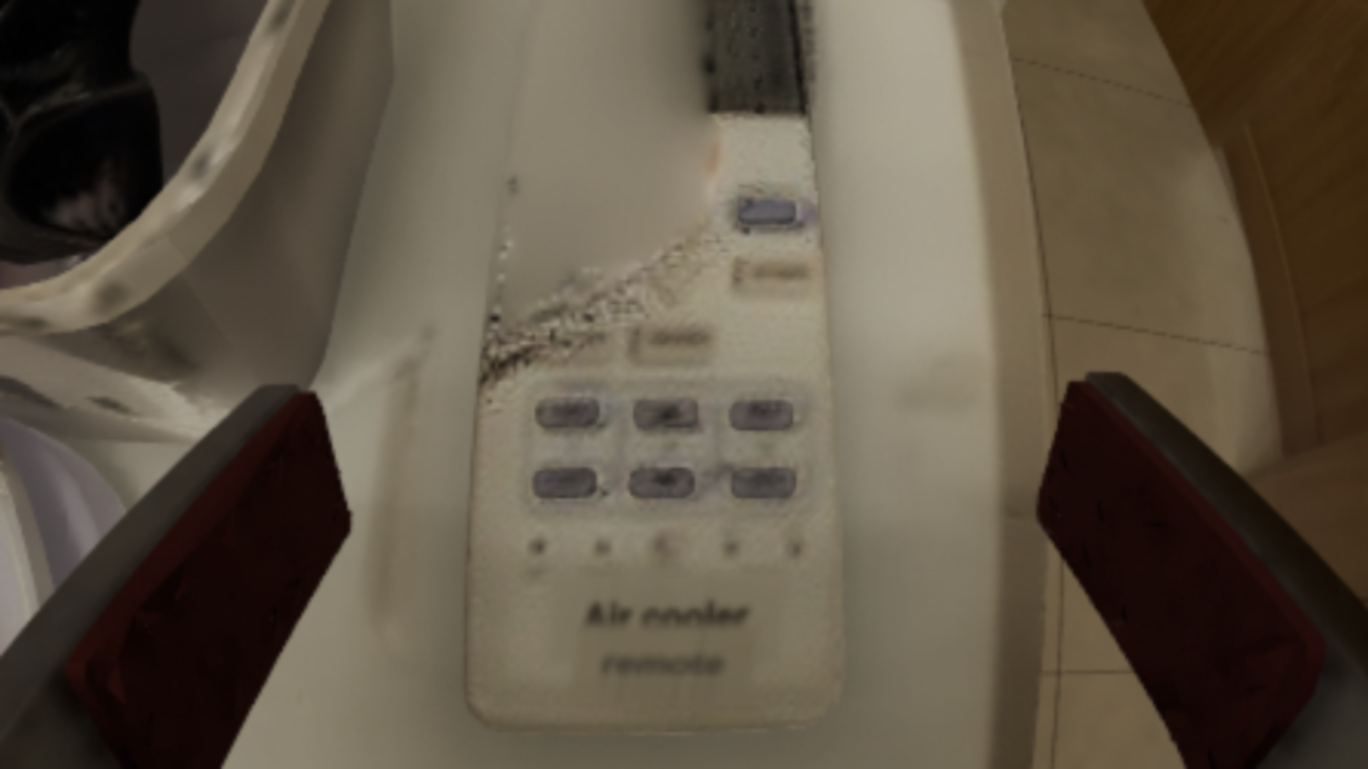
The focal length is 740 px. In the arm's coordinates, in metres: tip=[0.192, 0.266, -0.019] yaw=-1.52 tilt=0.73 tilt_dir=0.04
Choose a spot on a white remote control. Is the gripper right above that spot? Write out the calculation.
White remote control: pixel (647, 349)
Going straight down, the gripper lands at: (693, 506)
Error right in the picture ≈ -0.006 m
Error up in the picture ≈ 0.023 m
Picture right, in the arm's axes = (cos(yaw), sin(yaw)) = (cos(-1.52), sin(-1.52)) = (0.051, -0.999)
Picture up, in the arm's axes = (-sin(yaw), cos(yaw)) = (0.999, 0.051)
Move = error right × picture right + error up × picture up = -0.006 × (0.051, -0.999) + 0.023 × (0.999, 0.051) = (0.023, 0.007) m
New position = tip + move = (0.192, 0.266) + (0.023, 0.007) = (0.215, 0.273) m
Distance to move = √(0.023² + 0.007²) = 0.024 m
Lined up (within 0.02 m)? 0.024 ≥ 0.02, so no
